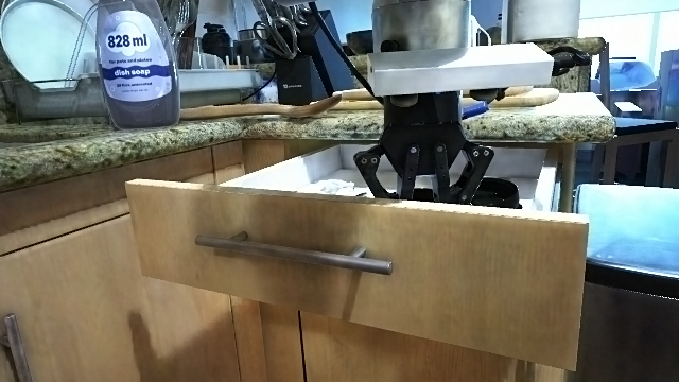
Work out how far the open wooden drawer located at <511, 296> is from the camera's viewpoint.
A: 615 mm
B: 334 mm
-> B
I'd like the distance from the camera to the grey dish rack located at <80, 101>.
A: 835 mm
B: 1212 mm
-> A
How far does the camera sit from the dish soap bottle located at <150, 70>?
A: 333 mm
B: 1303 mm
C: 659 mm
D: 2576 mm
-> C
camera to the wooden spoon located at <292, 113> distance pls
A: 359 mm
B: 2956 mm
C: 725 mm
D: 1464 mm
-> C
